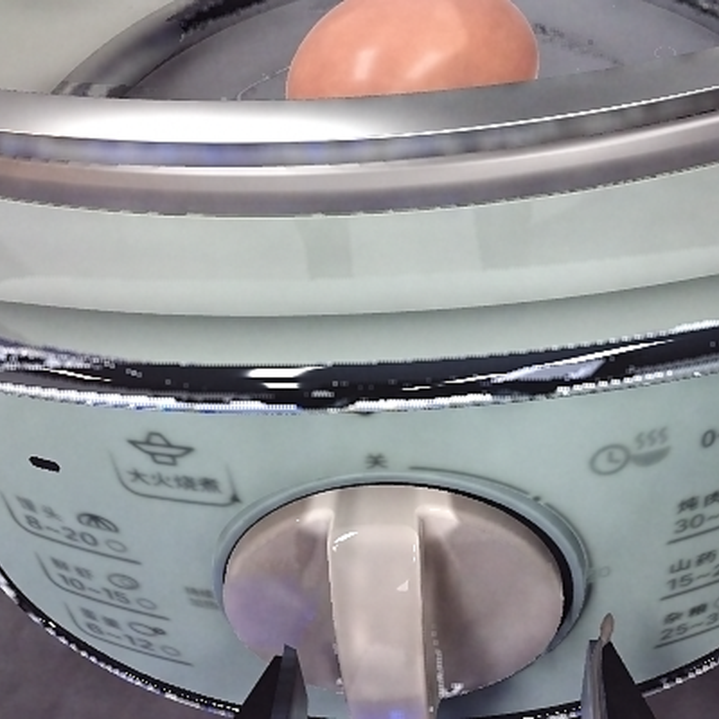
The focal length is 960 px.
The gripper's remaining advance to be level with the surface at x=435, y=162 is 1 centimetre.
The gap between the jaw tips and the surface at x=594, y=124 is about 6 centimetres.
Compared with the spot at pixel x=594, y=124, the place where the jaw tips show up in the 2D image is lower.
